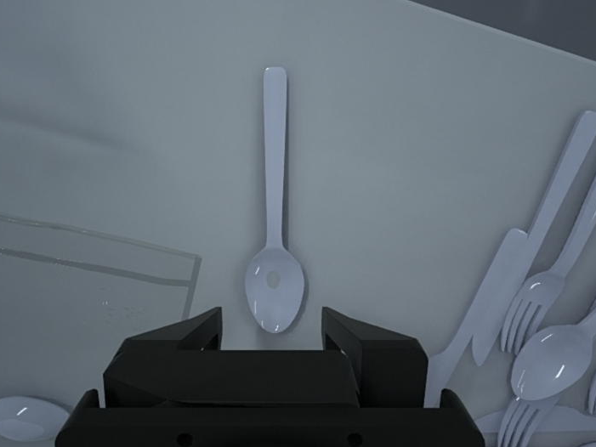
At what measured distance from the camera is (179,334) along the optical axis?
13.7 centimetres

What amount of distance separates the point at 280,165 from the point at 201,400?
0.136 meters

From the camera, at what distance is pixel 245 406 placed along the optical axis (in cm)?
11.0

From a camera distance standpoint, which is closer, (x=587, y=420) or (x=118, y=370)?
(x=118, y=370)

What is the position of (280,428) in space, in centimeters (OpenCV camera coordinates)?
(-0.5, 4.8, 10.0)

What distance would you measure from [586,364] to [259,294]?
0.627 feet

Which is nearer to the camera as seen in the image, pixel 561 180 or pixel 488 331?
pixel 561 180

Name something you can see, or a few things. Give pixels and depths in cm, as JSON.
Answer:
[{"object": "white spoon", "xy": [263, 308], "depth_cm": 24.9}, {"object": "white knife", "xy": [457, 346], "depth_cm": 26.5}, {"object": "white fork", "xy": [542, 285], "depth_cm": 25.5}]

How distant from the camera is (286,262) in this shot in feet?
0.790

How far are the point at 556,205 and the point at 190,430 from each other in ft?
0.747

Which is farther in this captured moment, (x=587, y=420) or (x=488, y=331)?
(x=587, y=420)

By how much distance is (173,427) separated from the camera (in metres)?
0.099

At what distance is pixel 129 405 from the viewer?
0.380ft

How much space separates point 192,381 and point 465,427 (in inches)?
2.74

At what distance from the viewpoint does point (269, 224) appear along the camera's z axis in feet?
0.748

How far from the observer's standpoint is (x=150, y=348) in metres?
0.124

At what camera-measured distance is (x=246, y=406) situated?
110mm

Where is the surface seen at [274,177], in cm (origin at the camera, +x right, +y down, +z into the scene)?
(-1.4, -2.5, 22.2)
